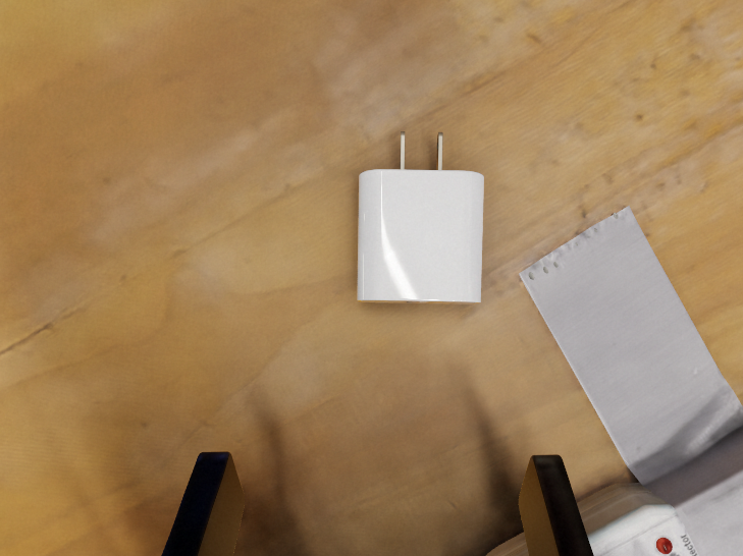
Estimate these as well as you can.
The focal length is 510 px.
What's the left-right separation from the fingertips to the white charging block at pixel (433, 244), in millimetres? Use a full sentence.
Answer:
The off-center distance of the white charging block at pixel (433, 244) from the gripper centerline is 16mm to the right.
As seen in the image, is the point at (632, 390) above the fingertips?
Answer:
Yep.
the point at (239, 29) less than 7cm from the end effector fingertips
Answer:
nope
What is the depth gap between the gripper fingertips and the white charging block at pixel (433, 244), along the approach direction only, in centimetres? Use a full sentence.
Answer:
The white charging block at pixel (433, 244) lies ahead of the gripper tips, along the gripper axis, by 5.9cm.
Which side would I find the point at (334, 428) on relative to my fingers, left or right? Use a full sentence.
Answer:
For alignment with the point at (334, 428), the direction of travel is left.
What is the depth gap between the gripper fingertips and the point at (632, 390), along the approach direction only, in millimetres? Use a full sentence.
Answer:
Ignoring sideways offset, the point at (632, 390) is ahead of the fingertips along the approach axis by 48mm.
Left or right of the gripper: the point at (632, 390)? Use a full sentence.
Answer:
To center on the point at (632, 390), the arm must translate right.
